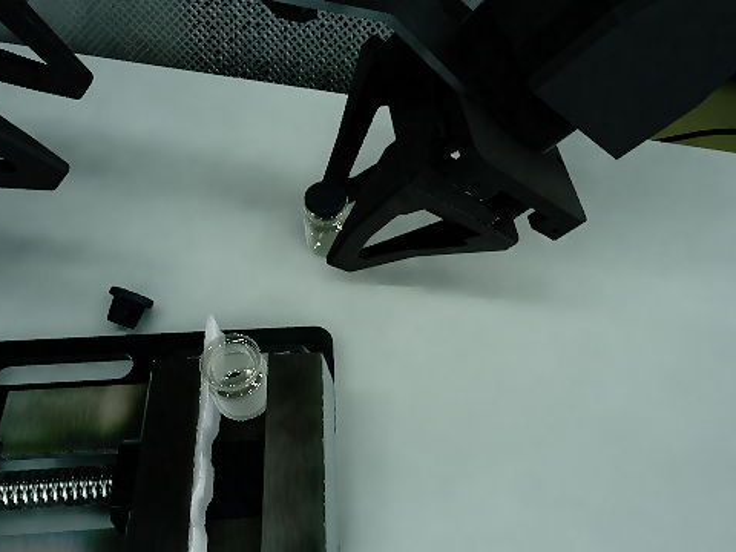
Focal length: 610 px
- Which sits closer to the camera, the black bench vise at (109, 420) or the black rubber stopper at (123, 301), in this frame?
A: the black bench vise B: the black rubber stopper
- A
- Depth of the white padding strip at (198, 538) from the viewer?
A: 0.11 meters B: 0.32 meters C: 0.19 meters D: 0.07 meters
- C
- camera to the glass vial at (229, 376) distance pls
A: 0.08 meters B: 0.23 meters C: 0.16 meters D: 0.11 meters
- B
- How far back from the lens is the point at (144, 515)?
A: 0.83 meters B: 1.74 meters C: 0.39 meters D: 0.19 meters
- D
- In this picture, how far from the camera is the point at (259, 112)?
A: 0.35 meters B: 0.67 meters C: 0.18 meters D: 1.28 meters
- A
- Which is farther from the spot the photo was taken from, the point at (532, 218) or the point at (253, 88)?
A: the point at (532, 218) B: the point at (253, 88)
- B
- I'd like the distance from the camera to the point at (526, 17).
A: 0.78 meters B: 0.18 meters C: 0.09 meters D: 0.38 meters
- B
